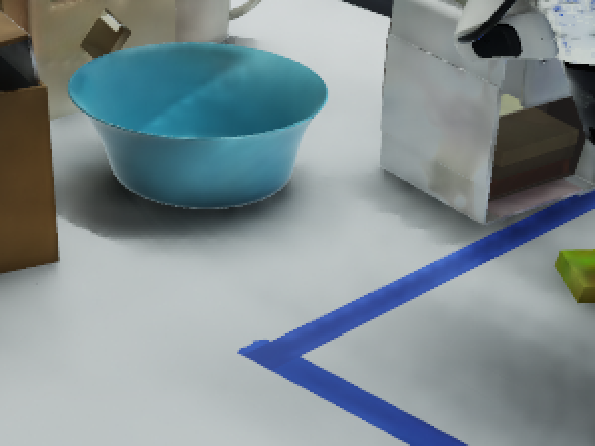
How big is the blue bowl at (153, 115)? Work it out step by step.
Physical size ≈ 14.4 cm
Edge pixels: (92, 125), (307, 125)
Size in the image = 307 - 92 = 215 px
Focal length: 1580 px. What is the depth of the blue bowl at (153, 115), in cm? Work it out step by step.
Depth = focal length * physical size / size in the image = 1580 * 14.4 / 215 = 105.8 cm
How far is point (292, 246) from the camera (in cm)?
104.6
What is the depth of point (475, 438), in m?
0.86
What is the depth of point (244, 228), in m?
1.07
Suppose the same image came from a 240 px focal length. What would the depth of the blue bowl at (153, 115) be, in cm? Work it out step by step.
Depth = focal length * physical size / size in the image = 240 * 14.4 / 215 = 16.1 cm
